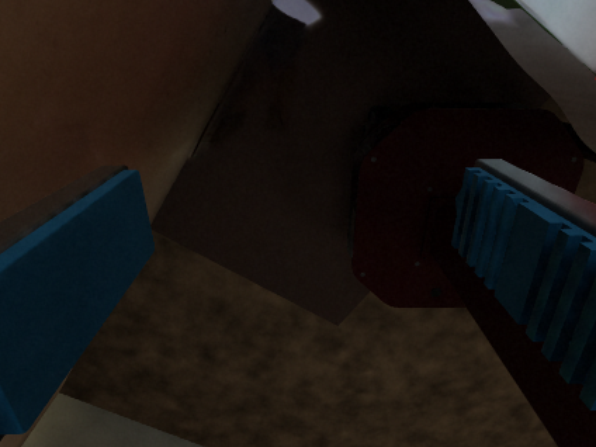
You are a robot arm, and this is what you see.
the surface at [366, 166] distance from viewpoint: 77cm.
the surface at [314, 343] distance from viewpoint: 146cm.
the surface at [222, 297] distance from viewpoint: 135cm.
the surface at [148, 329] distance from viewpoint: 142cm.
the surface at [488, 172] distance from viewpoint: 7cm.
the surface at [56, 314] distance from viewpoint: 5cm.
